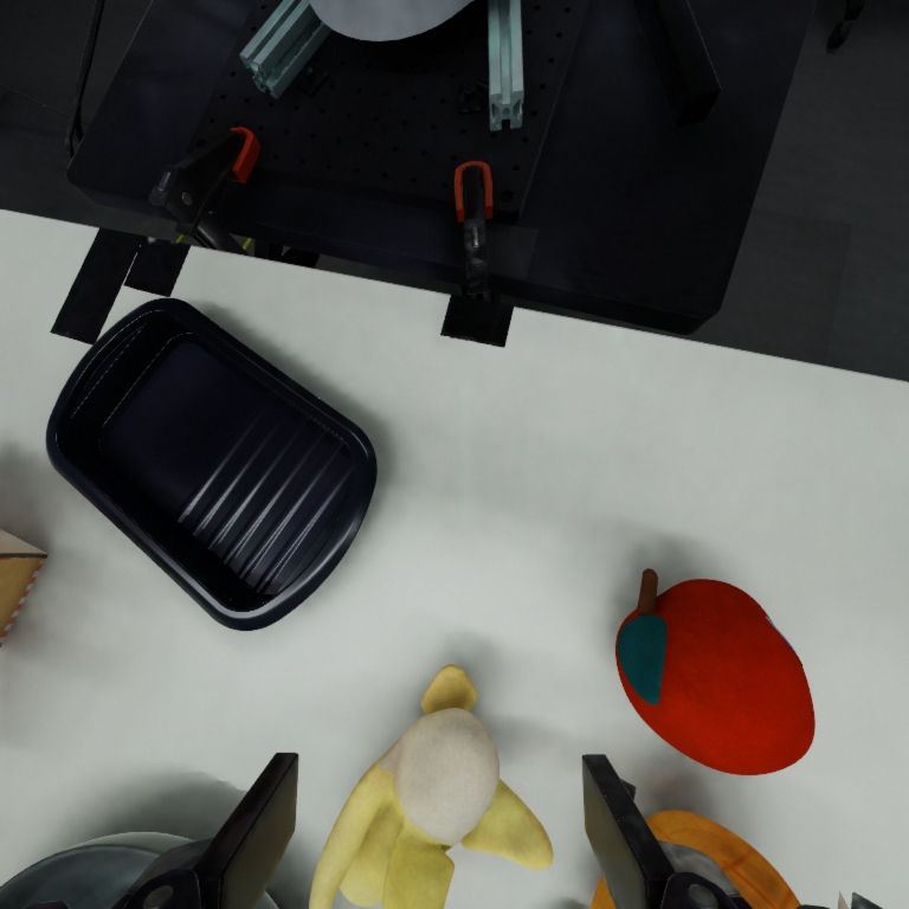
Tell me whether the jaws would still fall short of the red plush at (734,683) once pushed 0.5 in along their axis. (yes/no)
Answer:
Yes
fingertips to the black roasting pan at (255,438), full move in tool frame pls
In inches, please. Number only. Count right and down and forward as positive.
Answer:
(-5.8, -5.2, 5.5)
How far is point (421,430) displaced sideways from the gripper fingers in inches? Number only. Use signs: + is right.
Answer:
-0.8
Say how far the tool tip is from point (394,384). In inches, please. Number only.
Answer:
8.7
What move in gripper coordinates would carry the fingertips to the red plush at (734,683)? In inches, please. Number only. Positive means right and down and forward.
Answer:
(4.6, -0.5, 0.9)
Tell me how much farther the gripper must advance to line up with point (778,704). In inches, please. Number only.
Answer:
0.8
